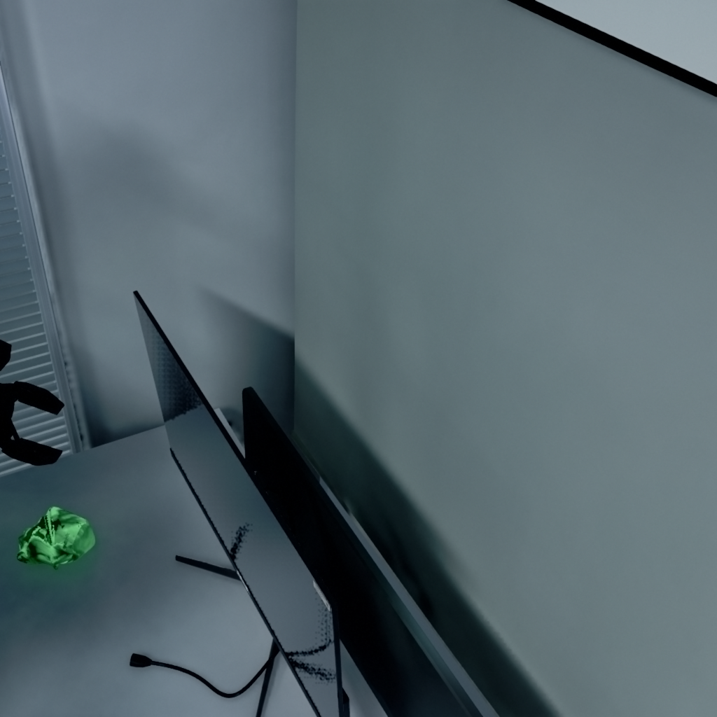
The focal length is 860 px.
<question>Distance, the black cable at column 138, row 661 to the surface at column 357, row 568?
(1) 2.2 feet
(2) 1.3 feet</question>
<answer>2</answer>
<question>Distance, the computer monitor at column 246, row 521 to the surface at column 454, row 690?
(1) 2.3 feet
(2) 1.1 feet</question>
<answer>2</answer>
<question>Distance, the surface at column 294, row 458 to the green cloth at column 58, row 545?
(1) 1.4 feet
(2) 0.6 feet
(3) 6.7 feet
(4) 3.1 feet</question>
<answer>1</answer>
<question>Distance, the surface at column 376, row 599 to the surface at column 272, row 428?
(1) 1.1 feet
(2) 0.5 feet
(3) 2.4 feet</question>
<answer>1</answer>
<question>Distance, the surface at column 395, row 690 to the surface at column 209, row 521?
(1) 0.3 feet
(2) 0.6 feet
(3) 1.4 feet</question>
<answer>3</answer>
